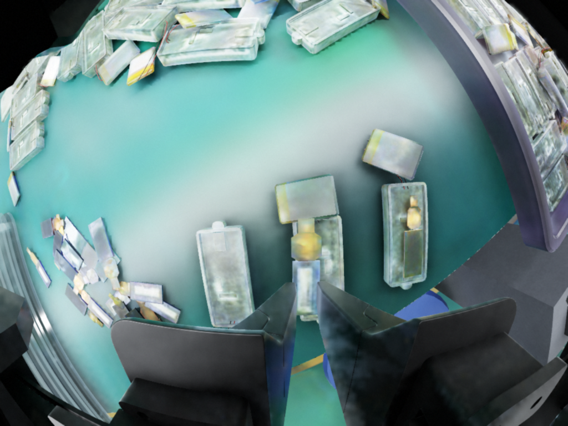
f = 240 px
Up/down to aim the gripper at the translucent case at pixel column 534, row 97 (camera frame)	up
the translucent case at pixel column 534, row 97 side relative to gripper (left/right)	right
